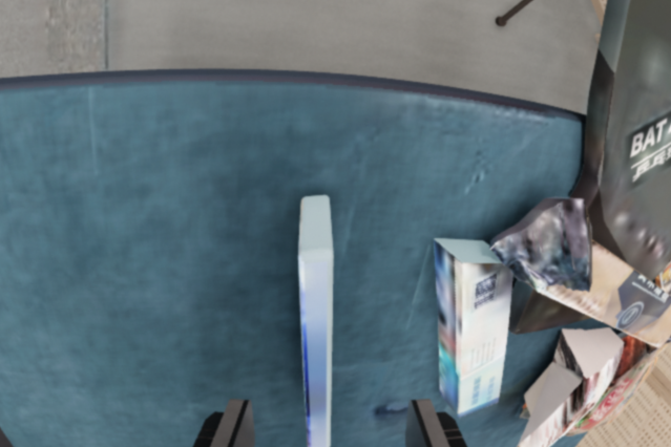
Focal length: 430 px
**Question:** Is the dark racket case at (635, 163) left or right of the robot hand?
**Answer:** Confirmed: right.

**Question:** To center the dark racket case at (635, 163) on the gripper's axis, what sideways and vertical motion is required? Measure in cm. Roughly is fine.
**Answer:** The sideways and vertical offset from the gripper's axis to the dark racket case at (635, 163) is 20 cm right and 9 cm up.

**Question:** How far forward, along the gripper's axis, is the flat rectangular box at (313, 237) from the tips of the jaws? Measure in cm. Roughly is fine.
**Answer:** About 5 cm.

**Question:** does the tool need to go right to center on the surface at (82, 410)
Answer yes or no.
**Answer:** No

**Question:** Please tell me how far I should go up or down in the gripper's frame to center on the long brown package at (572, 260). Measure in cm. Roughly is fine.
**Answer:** For the arm to point straight at the long brown package at (572, 260), its up/down shift in the gripper's frame is 4 cm up.

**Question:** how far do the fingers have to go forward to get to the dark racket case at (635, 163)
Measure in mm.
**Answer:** The dark racket case at (635, 163) is 112 mm ahead.

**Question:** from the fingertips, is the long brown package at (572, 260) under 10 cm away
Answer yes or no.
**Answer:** No

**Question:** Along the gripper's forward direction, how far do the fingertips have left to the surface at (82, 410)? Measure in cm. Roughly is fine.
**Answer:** It's 10 cm.

